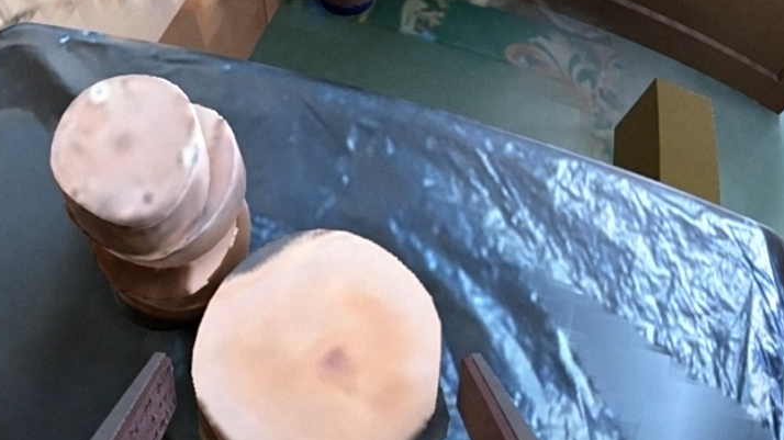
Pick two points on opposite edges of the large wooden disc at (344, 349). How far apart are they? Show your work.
Actual size ≈ 8.0 cm
Opposite edges: (192, 348), (441, 351)
Size in the image = √((441 - 192)² + (351 - 348)²) = 249 px
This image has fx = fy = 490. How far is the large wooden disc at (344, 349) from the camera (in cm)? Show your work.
Distance from the camera = focal length · actual size / size in the image = 490 · 8.0 / 249 = 15.7 cm
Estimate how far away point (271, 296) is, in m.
0.16
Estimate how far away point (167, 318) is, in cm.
17.8
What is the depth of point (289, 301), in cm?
15.6
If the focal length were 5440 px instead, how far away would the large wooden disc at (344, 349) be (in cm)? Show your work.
Distance from the camera = focal length · actual size / size in the image = 5440 · 8.0 / 249 = 174.8 cm
